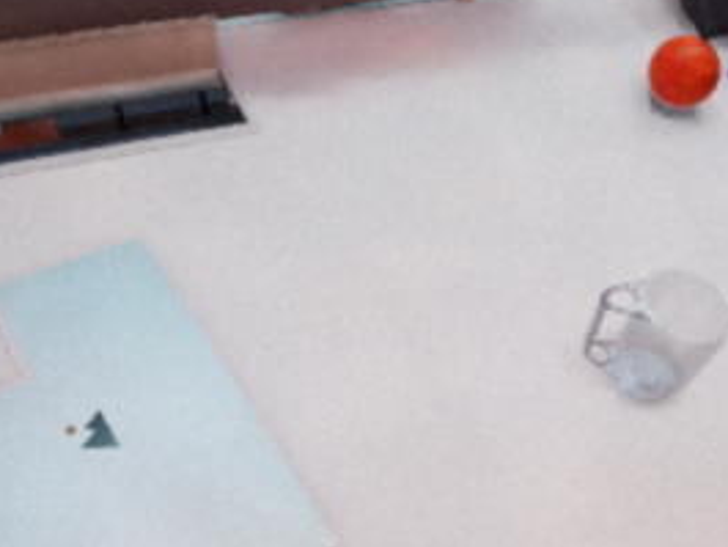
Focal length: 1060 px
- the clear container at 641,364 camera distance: 86.0 centimeters
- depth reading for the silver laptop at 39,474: 74.8 centimeters
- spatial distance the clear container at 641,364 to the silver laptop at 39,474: 47.3 centimeters
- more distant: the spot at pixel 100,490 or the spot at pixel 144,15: The spot at pixel 144,15
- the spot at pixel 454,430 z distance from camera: 85.6 centimeters
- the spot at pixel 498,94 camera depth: 114.2 centimeters
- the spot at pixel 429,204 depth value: 101.8 centimeters
